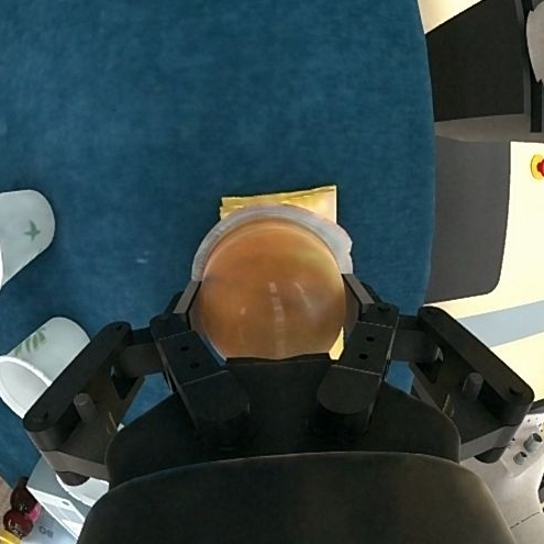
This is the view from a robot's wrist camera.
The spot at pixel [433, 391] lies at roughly 95 mm from the camera.
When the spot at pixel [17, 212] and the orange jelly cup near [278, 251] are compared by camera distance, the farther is the spot at pixel [17, 212].
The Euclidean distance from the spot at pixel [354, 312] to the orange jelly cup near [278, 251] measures 40 mm.
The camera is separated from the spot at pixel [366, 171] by 205 mm.
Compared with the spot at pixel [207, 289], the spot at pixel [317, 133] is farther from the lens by 64 mm.
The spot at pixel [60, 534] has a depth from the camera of 310 mm.
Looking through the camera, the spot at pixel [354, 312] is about 126 mm away.
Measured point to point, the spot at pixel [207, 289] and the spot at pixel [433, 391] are 98 mm apart.
